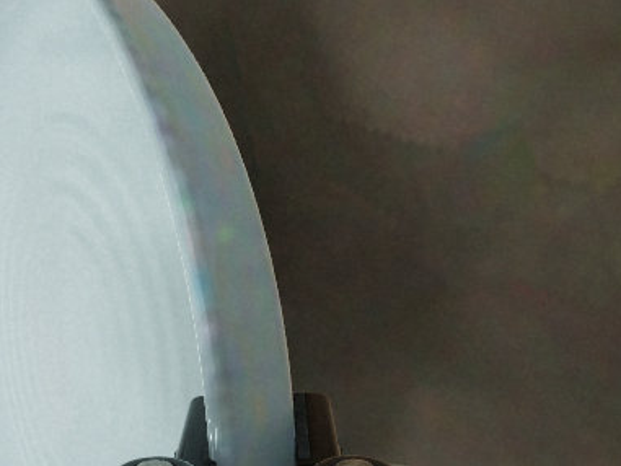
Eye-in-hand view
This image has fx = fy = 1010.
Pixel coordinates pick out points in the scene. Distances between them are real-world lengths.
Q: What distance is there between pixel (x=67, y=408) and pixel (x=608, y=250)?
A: 12.2cm
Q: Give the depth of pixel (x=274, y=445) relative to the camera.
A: 15.1cm
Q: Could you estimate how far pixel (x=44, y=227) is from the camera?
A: 22.8cm
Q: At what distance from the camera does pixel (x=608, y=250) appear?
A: 17.8cm
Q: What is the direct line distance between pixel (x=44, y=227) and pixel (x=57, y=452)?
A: 5.3cm
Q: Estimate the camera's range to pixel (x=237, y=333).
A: 14.5cm
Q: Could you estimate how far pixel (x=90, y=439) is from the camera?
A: 21.6cm
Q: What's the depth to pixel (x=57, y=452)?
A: 23.4cm
